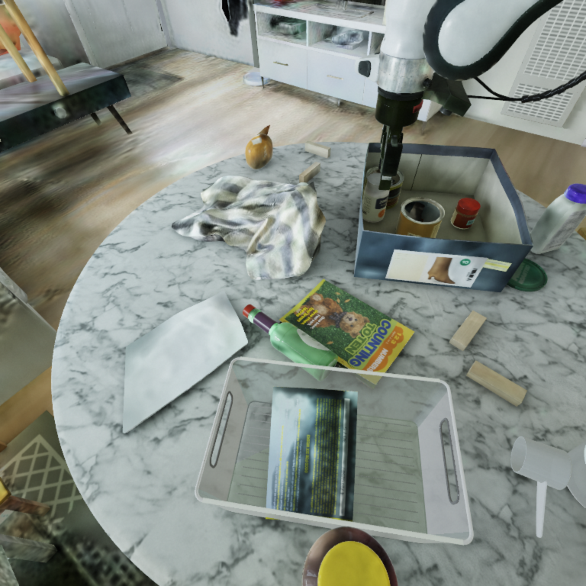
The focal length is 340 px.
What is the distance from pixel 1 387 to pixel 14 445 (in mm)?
210

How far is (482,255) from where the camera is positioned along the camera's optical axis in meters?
0.561

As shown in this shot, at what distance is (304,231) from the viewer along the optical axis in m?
0.665

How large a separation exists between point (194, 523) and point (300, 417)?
18.4 centimetres

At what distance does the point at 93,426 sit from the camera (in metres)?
0.491

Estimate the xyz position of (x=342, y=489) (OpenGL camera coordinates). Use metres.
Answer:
(0.058, -0.232, -0.398)

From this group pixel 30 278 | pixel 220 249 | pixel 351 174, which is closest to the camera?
pixel 220 249

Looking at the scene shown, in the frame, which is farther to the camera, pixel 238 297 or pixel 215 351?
pixel 238 297

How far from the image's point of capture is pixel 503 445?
45.8 centimetres

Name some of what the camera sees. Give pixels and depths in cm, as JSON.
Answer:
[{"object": "clear bin", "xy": [414, 498], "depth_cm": 42.0}, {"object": "green bottle", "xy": [279, 334], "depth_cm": 52.8}, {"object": "wooden block", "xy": [498, 386], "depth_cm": 49.5}, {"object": "flat sheet", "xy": [163, 378], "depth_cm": 52.4}, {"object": "striped cloth", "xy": [262, 214], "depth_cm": 72.4}]

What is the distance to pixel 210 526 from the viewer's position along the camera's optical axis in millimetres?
410

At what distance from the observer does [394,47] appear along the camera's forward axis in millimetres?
495

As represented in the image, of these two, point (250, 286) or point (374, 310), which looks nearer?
point (374, 310)

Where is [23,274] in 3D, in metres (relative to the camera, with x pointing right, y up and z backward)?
(-1.381, 0.096, -1.730)

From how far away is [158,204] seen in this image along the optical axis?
0.826 metres

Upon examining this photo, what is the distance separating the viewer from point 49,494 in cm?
109.0

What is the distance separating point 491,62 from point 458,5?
0.240 feet

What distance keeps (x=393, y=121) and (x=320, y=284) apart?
0.305 m
